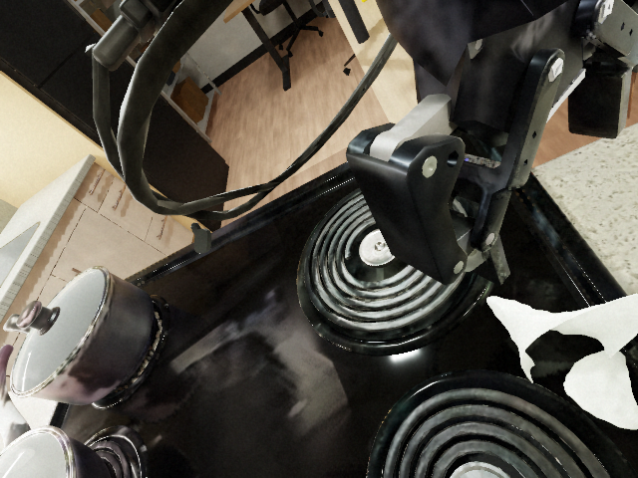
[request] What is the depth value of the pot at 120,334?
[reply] Around 472 millimeters.
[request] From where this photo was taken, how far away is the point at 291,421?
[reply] Estimated at 339 millimeters.
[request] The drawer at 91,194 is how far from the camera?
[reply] Roughly 1696 millimeters from the viewpoint.
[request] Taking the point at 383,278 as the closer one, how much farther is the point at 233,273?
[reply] 106 millimeters more distance.
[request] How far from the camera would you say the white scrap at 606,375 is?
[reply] About 231 millimeters.
